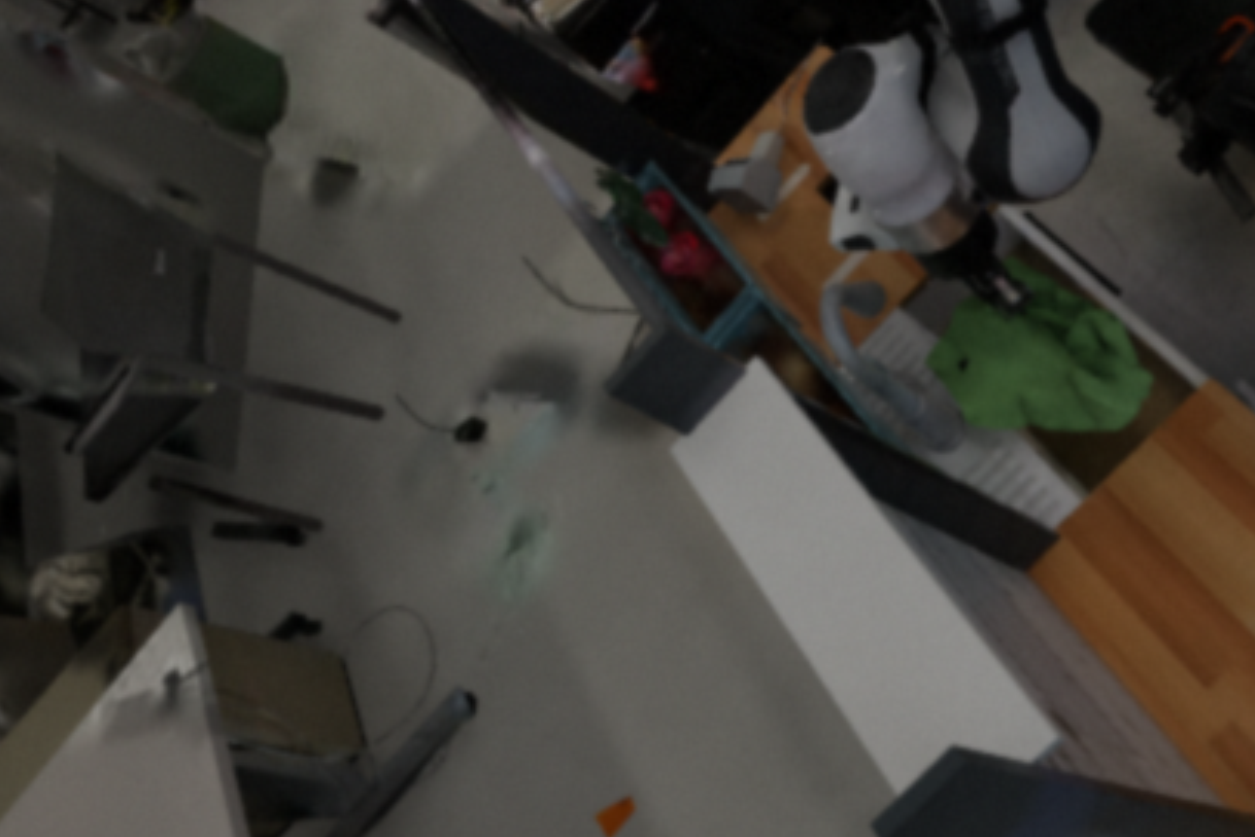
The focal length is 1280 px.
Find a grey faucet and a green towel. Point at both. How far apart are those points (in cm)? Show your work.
Grey faucet: at (907, 399), depth ≈ 124.3 cm
Green towel: at (1105, 378), depth ≈ 117.1 cm
Gap in the image plane ≈ 17.3 cm
Depth gap = 124.3 − 117.1 = 7.2 cm
Distance = √(gap in the image plane² + depth gap²) = √(17.3² + 7.2²) = 18.7 cm
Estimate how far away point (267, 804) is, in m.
2.321
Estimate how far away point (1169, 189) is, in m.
1.921
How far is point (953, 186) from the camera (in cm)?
102.1
